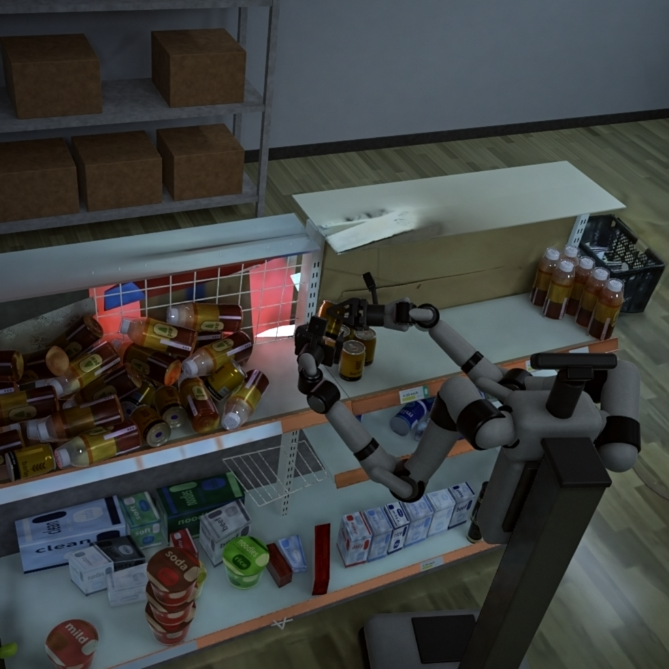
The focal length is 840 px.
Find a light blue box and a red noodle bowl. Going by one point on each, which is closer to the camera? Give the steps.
Light blue box: pixel (83, 520), depth ≈ 255.6 cm
Red noodle bowl: pixel (174, 573), depth ≈ 227.9 cm
Compare the depths: 227.9 < 255.6
Closer: red noodle bowl
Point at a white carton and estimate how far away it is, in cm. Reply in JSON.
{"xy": [92, 577], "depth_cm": 248.5}
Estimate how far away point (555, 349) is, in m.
2.459
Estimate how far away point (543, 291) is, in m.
2.609
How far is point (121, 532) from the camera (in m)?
2.592
